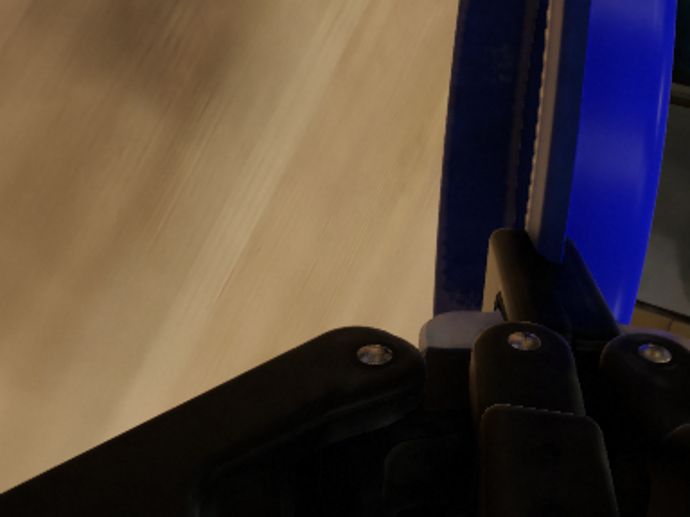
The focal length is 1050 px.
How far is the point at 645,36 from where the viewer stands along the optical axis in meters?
0.171

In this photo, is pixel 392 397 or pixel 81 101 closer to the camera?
pixel 392 397

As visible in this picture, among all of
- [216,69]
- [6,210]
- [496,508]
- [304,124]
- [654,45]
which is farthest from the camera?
[304,124]

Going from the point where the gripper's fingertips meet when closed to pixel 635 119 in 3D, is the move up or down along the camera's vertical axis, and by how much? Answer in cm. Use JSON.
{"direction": "up", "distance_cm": 2.7}

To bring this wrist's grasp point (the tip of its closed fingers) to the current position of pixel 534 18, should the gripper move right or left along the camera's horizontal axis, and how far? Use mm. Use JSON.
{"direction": "right", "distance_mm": 31}

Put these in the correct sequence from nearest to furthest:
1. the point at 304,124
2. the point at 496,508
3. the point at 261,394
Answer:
the point at 496,508 → the point at 261,394 → the point at 304,124

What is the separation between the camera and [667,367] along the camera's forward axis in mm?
123

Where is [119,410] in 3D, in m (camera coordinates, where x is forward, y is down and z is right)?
(0.415, 0.060, -0.088)

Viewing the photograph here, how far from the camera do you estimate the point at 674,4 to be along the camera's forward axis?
0.575 ft

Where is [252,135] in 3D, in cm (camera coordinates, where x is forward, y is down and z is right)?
(43.7, -5.1, -3.8)

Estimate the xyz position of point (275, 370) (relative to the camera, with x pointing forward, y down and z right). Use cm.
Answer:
(11.5, 1.2, -0.8)

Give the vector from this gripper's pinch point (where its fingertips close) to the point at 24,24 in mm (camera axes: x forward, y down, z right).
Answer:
(151, -75, -127)

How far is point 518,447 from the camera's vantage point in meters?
0.097

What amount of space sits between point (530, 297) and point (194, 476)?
0.203 ft

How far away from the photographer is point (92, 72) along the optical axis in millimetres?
351

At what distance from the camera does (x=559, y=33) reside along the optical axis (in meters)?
0.152

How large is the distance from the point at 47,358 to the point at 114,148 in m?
0.077

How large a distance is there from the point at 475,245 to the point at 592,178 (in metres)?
0.175

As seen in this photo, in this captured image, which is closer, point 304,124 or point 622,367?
point 622,367

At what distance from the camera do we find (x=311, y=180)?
1.594 ft

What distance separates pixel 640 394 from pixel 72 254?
282 mm

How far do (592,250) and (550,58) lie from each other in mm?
36

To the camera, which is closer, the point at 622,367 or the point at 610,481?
the point at 610,481

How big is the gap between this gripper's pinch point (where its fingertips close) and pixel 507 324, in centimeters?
4.4

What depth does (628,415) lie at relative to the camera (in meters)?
0.117

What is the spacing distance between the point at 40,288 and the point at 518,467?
291 millimetres

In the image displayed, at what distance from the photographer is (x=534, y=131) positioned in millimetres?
314
